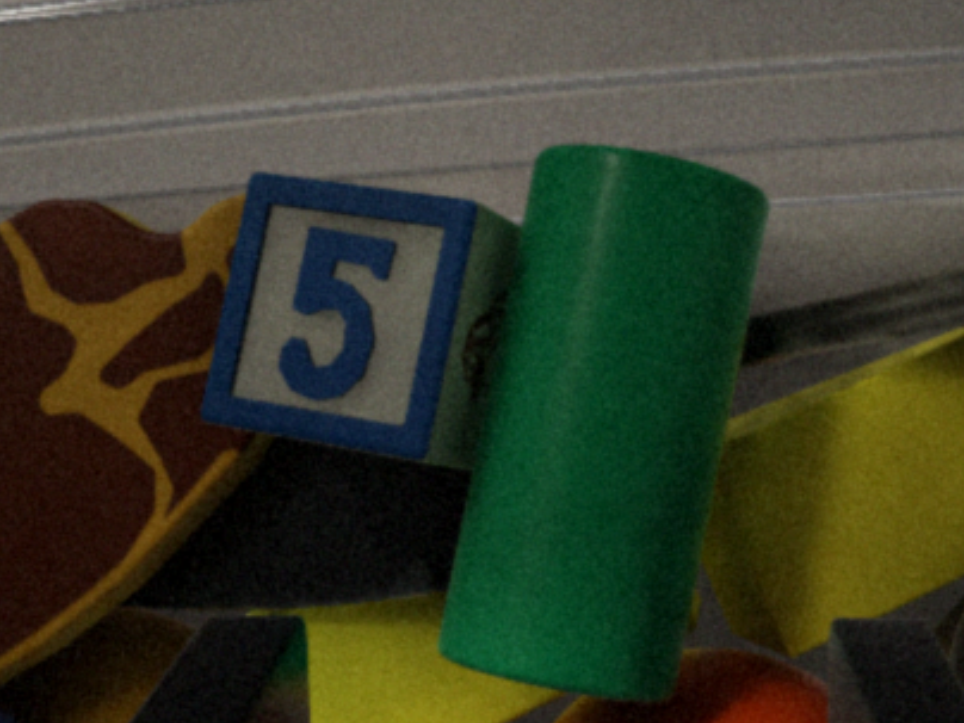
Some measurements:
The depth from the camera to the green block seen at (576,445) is 188 mm.
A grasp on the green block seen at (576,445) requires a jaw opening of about 28 mm.
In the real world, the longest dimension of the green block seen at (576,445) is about 60 mm.
